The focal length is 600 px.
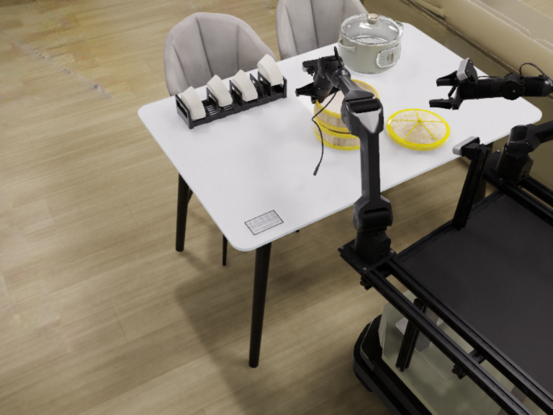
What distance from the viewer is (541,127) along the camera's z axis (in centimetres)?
176.3

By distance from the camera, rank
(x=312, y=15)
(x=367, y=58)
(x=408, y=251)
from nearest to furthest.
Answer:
(x=408, y=251) < (x=367, y=58) < (x=312, y=15)

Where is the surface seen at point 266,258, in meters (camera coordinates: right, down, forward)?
(-0.031, 0.161, 1.894)

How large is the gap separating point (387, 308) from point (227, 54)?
115.8cm

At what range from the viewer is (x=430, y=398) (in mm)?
1825

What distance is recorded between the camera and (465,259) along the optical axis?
1.70 meters

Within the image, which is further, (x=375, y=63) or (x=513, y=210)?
(x=375, y=63)

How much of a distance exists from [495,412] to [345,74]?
1.10 metres

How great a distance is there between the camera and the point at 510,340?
1515mm

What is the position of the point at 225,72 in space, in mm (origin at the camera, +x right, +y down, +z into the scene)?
(-204, -541, 2391)

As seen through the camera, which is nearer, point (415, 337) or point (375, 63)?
point (415, 337)

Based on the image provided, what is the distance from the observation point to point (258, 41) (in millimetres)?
2346

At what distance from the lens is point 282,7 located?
2429 mm

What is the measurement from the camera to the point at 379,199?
5.119 feet

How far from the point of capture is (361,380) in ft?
7.20

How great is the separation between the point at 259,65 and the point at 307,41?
0.54 meters

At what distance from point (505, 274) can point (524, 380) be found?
1.105 feet
